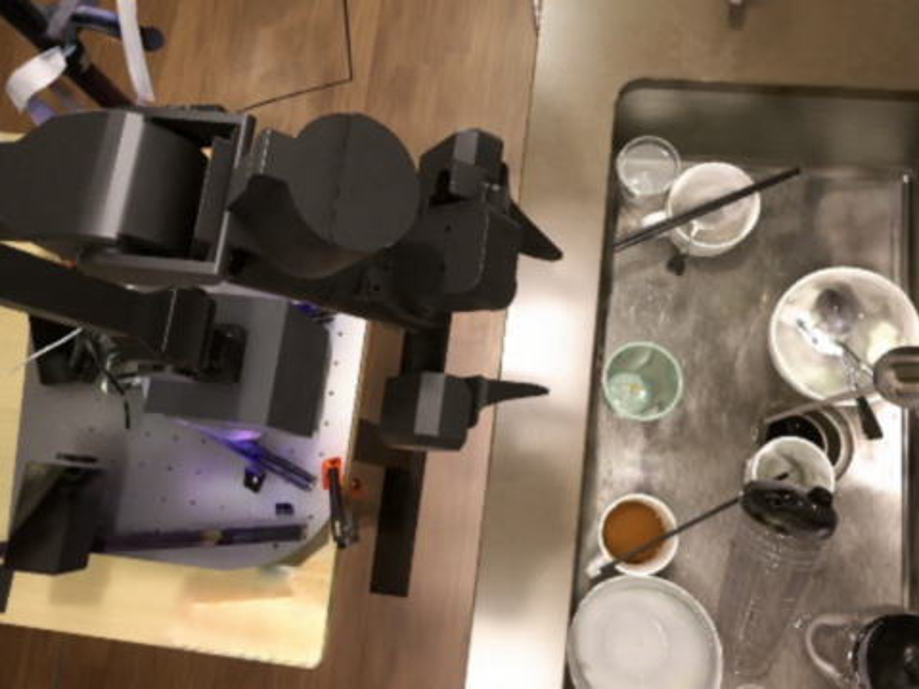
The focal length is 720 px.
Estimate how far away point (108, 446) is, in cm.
96.6
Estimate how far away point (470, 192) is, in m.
0.35
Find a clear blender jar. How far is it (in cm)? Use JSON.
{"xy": [787, 567], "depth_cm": 72.0}
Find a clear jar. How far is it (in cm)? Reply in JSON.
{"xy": [828, 630], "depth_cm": 74.0}
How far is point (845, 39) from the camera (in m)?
0.79
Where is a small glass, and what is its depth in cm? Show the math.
Pixel: (659, 157)
Opposite edges: (623, 191), (669, 144)
Size in pixels = √((669 - 623)² + (191 - 144)²) = 66 px
True size ≈ 8.2 cm
Distance = focal length · true size / size in pixels = 720 · 8.2 / 66 = 89.5 cm
